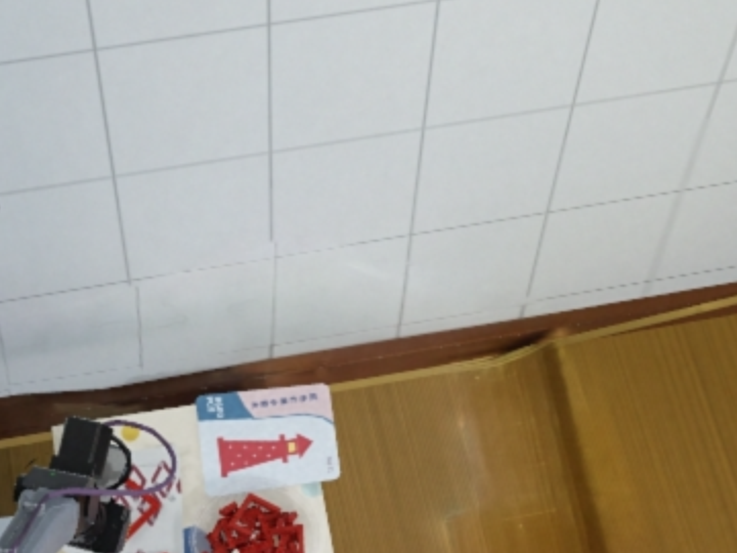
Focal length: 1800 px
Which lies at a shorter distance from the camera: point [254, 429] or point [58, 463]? point [58, 463]
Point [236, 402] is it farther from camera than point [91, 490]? yes
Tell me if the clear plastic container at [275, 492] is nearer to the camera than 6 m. yes
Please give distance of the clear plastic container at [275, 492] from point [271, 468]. 0.07 m
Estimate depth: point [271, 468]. 2.43 m
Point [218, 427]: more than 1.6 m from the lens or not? yes
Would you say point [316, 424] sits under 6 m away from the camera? yes
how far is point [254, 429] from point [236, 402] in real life 0.05 m
